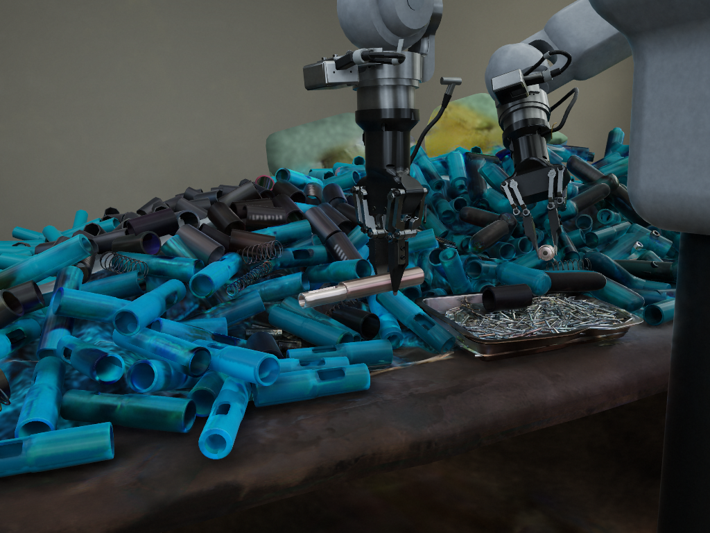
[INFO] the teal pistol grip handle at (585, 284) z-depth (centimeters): 86.5
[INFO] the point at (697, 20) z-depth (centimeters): 41.5
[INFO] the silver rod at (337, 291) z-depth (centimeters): 62.7
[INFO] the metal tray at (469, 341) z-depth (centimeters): 70.2
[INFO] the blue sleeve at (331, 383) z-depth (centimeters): 59.8
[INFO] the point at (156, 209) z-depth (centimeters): 115.1
